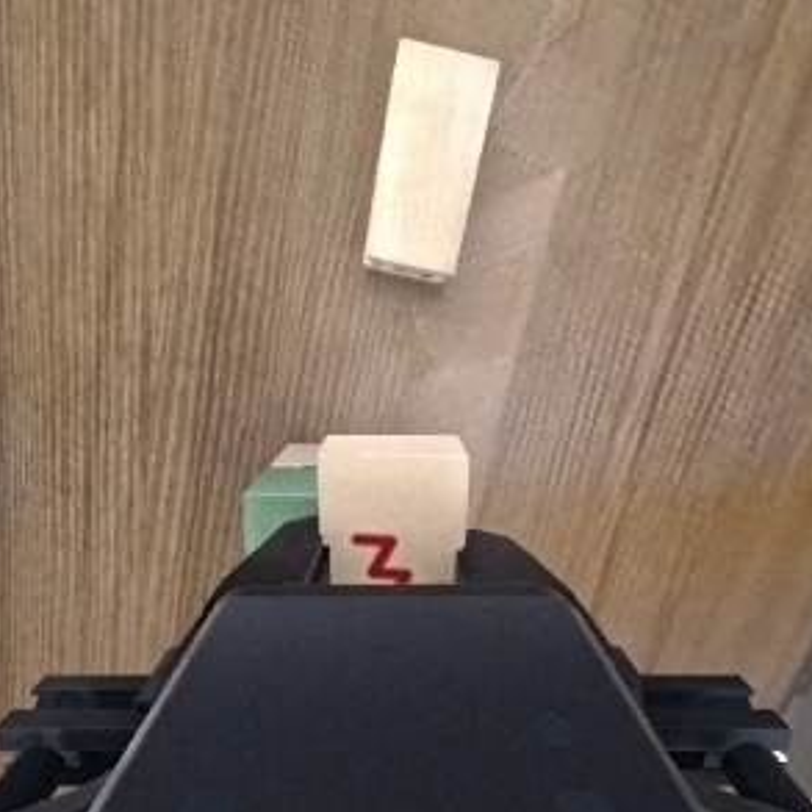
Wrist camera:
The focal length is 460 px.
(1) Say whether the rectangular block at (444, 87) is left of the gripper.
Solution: nope
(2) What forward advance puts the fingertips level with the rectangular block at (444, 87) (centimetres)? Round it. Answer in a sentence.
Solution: Only counting the approach direction, the rectangular block at (444, 87) is forward of the fingertip plane by 6 centimetres.
